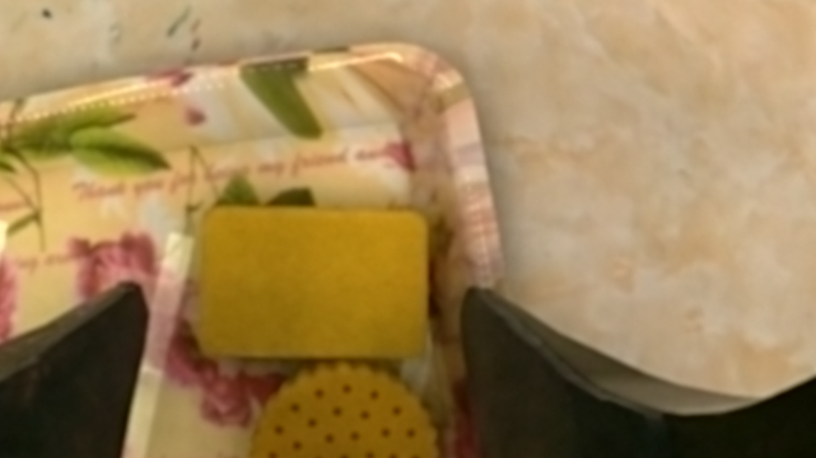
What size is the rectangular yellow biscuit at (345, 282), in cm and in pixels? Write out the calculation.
True size ≈ 5.6 cm
Endpoints: (200, 279), (427, 285)
Size in pixels = √((427 - 200)² + (285 - 279)²) = 227 px
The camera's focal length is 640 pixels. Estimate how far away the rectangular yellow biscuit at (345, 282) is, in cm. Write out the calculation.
Depth = focal length × true size / size in pixels = 640 × 5.6 / 227 = 15.8 cm
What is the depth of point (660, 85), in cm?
18.2
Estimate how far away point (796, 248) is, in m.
0.176
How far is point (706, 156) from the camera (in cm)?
17.9
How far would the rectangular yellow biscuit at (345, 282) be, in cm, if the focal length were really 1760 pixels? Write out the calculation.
Depth = focal length × true size / size in pixels = 1760 × 5.6 / 227 = 43.4 cm
